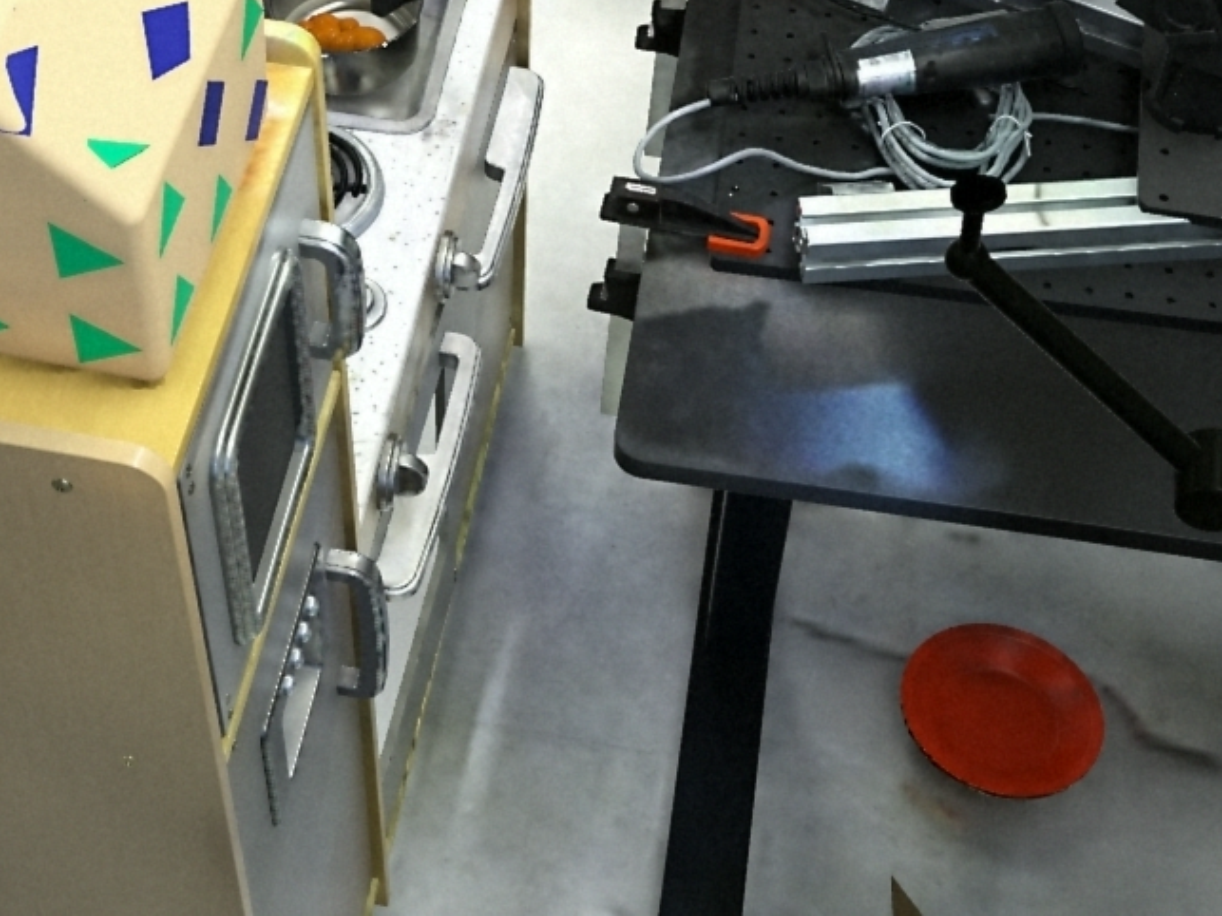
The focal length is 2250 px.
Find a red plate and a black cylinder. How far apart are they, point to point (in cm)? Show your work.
Red plate: pixel (954, 700), depth ~ 199.9 cm
Black cylinder: pixel (975, 48), depth ~ 149.4 cm
Offset in the image plane ~ 56.0 cm
Depth offset = 199.9 - 149.4 = 50.5 cm
Straight-line distance = sqrt(offset in the image plane**2 + depth offset**2) = sqrt(56.0**2 + 50.5**2) = 75.4 cm
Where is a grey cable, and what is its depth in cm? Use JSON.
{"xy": [1008, 132], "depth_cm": 147.6}
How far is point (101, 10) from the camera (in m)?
0.97
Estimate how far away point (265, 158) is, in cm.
111.9
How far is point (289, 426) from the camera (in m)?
1.24
